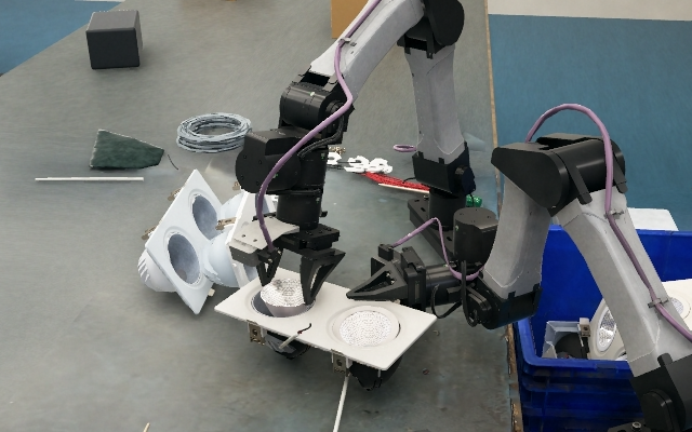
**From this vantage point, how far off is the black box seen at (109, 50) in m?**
2.37 m

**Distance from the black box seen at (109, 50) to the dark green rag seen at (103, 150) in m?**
0.61 m

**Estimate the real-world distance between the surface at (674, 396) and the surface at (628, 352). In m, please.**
0.07 m

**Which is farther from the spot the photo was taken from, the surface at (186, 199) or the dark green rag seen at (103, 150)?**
The dark green rag seen at (103, 150)

